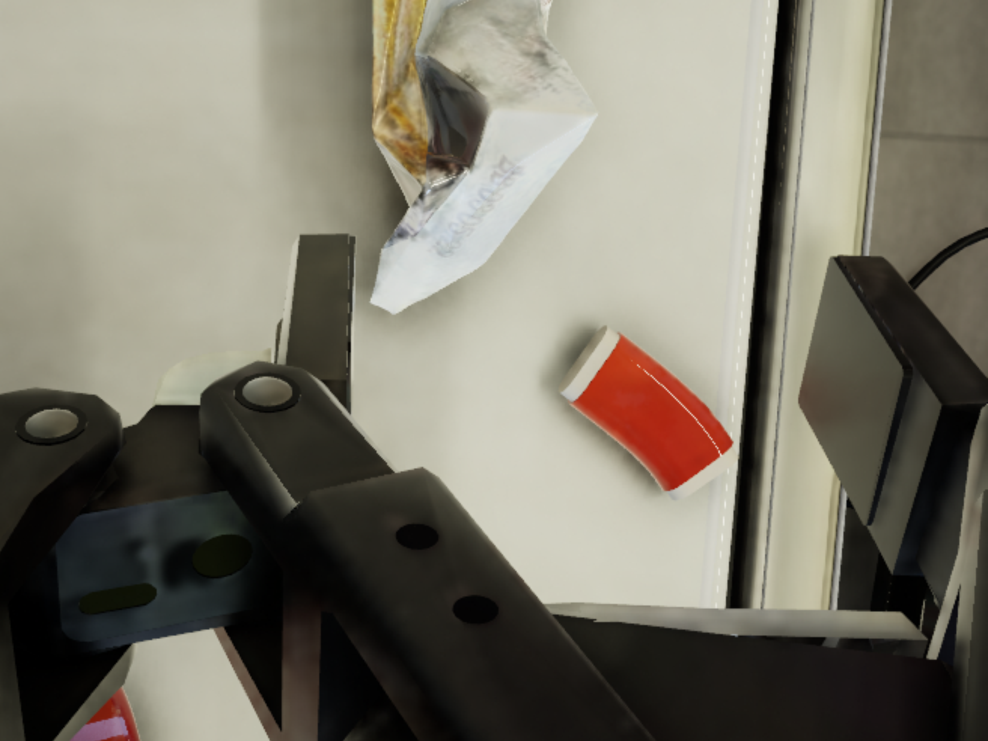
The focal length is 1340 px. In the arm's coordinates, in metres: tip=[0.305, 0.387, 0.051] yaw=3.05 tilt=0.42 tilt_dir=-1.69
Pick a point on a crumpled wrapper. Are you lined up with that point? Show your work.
Crumpled wrapper: pixel (514, 97)
Spot straight below the gripper: (503, 287)
Offset right in the image ~ -0.005 m
Offset up in the image ~ 0.030 m
Image right, in the arm's axes = (cos(yaw), sin(yaw)) = (cos(3.05), sin(3.05)) = (-0.996, 0.091)
Image up, in the arm's axes = (-sin(yaw), cos(yaw)) = (-0.091, -0.996)
Move = offset right * image right + offset up * image up = -0.005 * (-0.996, 0.091) + 0.030 * (-0.091, -0.996) = (0.002, -0.030) m
Goal = tip + move = (0.305, 0.387) + (0.002, -0.030) = (0.307, 0.357) m
Length of the move = sqrt(0.002**2 + (-0.030)**2) = 0.030 m
Lined up (within 0.02 m)? 0.030 >= 0.02, so no
